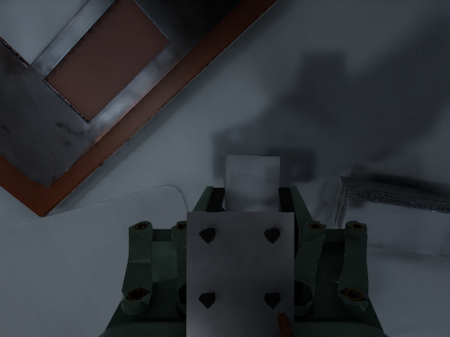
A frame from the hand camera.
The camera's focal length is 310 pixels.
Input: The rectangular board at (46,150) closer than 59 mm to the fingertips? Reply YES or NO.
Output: NO
